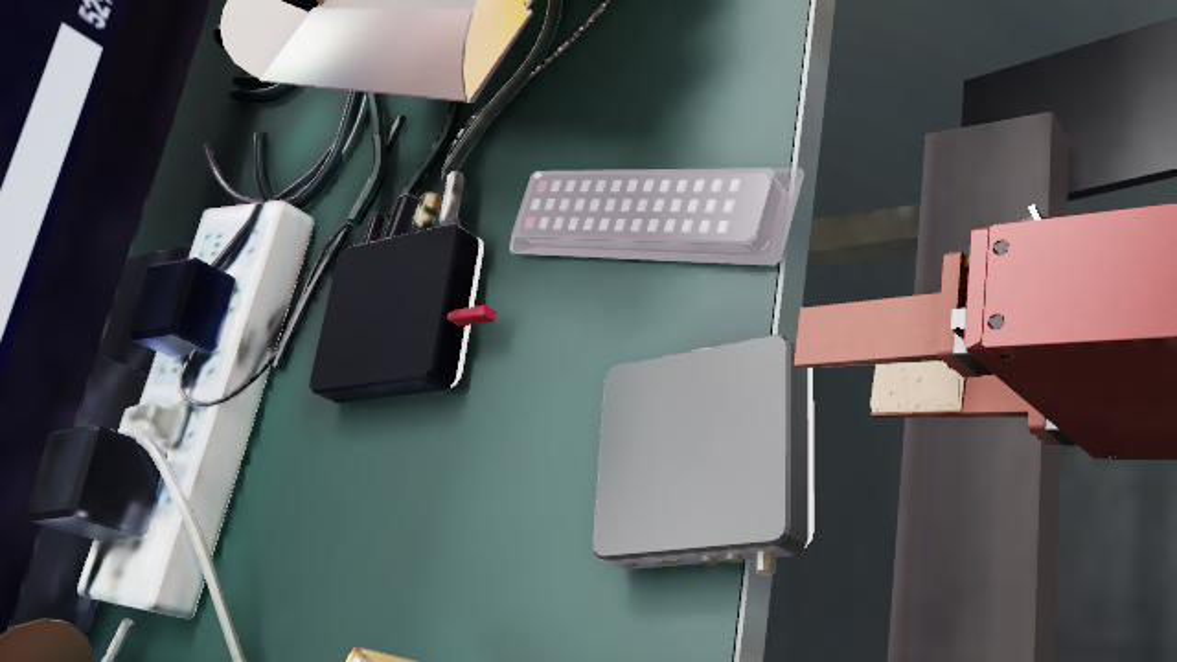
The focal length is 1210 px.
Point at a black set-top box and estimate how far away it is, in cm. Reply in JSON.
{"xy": [429, 278], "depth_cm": 73.8}
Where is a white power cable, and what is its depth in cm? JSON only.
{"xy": [232, 640], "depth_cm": 73.0}
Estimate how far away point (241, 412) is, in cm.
81.9
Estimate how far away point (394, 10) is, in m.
0.741
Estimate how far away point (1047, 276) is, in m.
0.379
